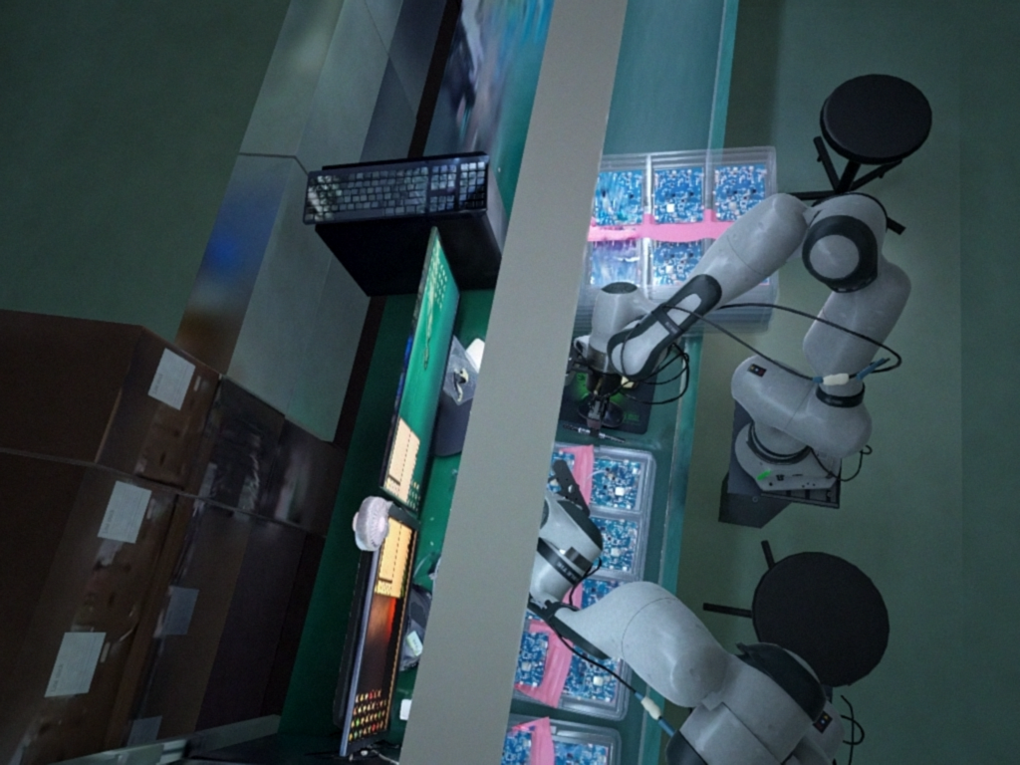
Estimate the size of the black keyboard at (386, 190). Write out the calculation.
Physical span ≈ 42.8 cm
Edge pixels: (304, 197), (488, 183)
Apparent span = √((488 - 304)² + (197 - 183)²) = 185 px
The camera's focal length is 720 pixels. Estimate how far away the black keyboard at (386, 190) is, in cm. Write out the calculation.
Distance from the camera = focal length × physical span / apparent span = 720 × 42.8 / 185 = 166.6 cm
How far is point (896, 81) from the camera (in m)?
2.212
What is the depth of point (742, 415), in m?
1.691
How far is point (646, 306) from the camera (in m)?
1.386
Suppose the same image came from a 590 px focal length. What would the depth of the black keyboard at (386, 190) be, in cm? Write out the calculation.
Distance from the camera = focal length × physical span / apparent span = 590 × 42.8 / 185 = 136.5 cm
